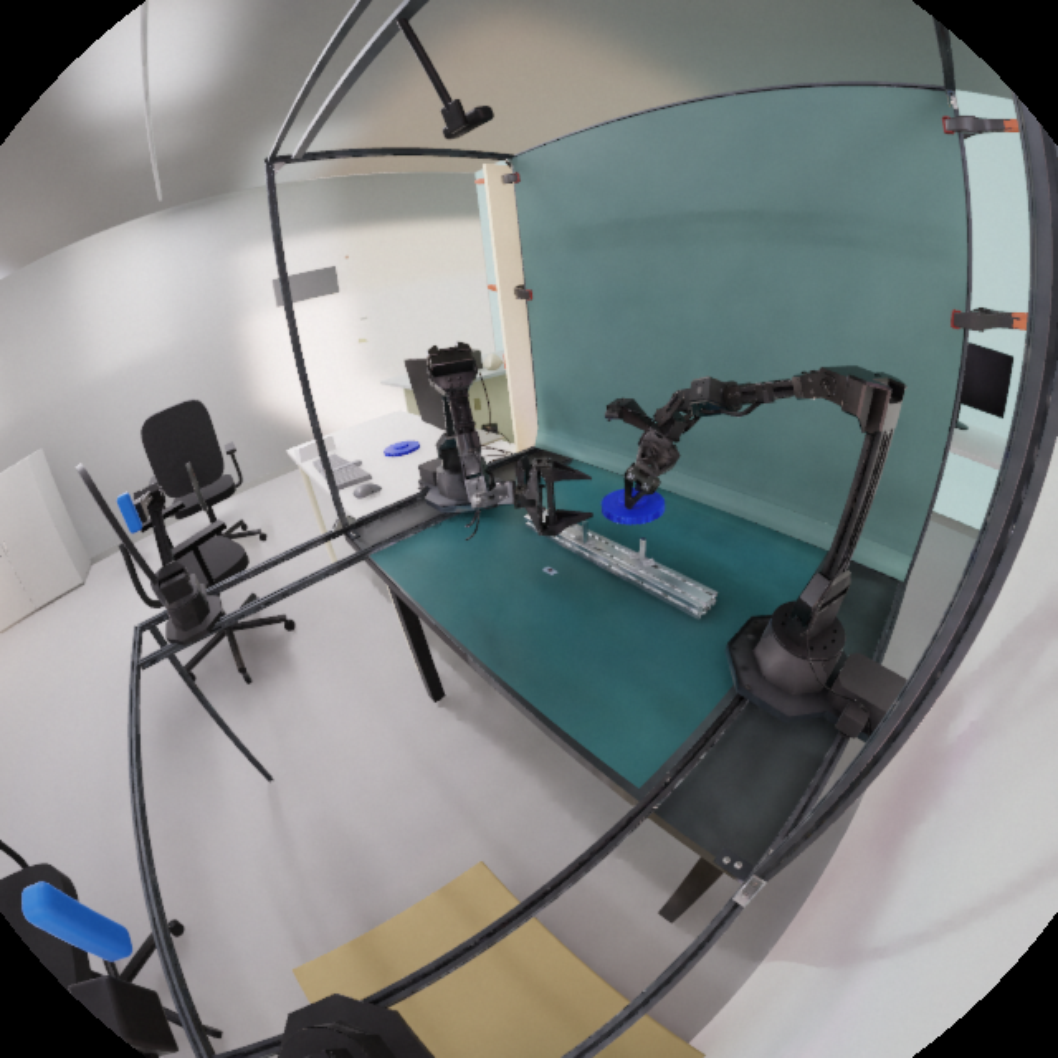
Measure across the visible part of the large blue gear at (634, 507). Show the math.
Real size ≈ 11.9 cm
Opposite edges: (602, 504), (664, 510)
Size in the image = √((664 − 602)² + (510 − 504)²) = 62 px
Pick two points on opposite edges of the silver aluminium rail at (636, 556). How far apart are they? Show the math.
Real size ≈ 9.1 cm
Opposite edges: (624, 579), (646, 539)
Size in the image = √((646 − 624)² + (579 − 539)²) = 46 px
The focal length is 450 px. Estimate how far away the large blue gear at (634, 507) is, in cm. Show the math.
Distance = focal length × real size / size in the image = 450 × 11.9 / 62 = 86.4 cm
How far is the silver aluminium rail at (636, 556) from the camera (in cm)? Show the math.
Distance = focal length × real size / size in the image = 450 × 9.1 / 46 = 89.0 cm
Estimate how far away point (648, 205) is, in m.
0.847
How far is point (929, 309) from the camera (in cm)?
50.4
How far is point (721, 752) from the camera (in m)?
0.528
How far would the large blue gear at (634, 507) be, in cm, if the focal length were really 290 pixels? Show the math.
Distance = focal length × real size / size in the image = 290 × 11.9 / 62 = 55.7 cm
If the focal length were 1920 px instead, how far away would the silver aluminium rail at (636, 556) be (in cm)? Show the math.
Distance = focal length × real size / size in the image = 1920 × 9.1 / 46 = 379.8 cm
